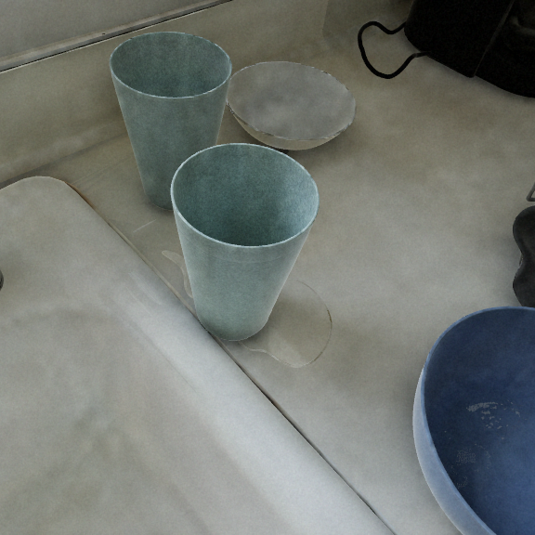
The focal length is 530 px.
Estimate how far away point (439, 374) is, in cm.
37.4
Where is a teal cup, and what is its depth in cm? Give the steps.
Location: (218, 193)
Edge pixels: (194, 303), (268, 147)
Apparent span = sqrt((268 - 194)**2 + (303 - 147)**2) = 173 px
Physical span ~ 11.8 cm
Distance from the camera = focal length * physical span / apparent span = 530 * 11.8 / 173 = 36.2 cm
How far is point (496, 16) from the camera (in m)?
0.614
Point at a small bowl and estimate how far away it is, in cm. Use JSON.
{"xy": [314, 103], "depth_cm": 58.3}
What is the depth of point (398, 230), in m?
0.490
